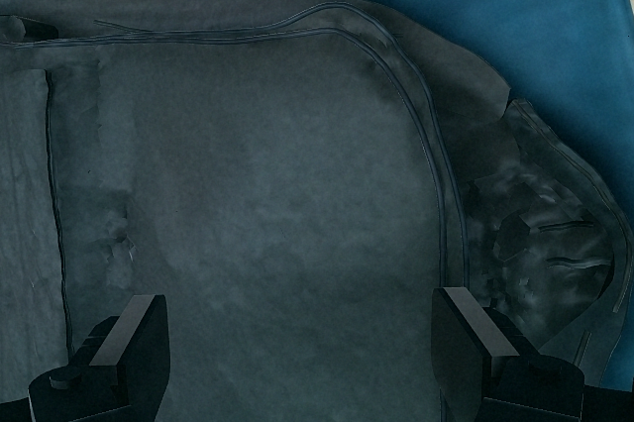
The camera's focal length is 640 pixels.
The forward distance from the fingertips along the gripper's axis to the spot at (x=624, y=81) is 63 millimetres.
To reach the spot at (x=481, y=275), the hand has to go right.
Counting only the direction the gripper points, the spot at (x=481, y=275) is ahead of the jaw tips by 59 millimetres.
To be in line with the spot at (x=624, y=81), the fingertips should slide 103 millimetres to the right.
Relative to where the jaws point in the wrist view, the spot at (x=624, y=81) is 55 millimetres up.
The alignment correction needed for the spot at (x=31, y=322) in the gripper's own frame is 106 millimetres to the left and 43 millimetres down.
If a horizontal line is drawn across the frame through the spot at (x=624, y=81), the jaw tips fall below it.
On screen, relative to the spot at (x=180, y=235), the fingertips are lower.
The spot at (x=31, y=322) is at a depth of 257 millimetres.
